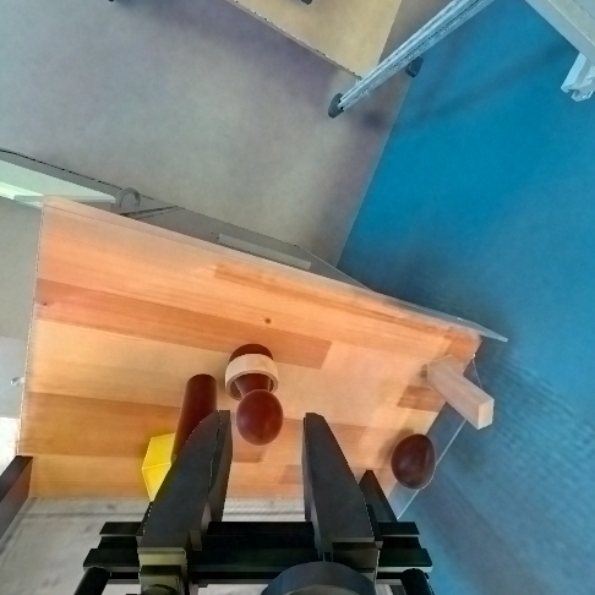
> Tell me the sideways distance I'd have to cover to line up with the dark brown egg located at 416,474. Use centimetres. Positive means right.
14.7
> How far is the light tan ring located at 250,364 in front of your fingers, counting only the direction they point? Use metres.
0.065
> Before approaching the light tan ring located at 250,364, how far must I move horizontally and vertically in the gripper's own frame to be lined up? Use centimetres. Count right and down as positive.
[-1.5, 1.1]
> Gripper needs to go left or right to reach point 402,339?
right
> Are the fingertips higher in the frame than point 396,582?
yes
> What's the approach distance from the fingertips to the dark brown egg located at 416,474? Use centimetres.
9.3
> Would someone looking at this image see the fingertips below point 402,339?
yes
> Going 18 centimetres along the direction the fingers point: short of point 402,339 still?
no
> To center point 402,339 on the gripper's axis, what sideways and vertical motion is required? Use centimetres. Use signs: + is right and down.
[12.6, 2.3]
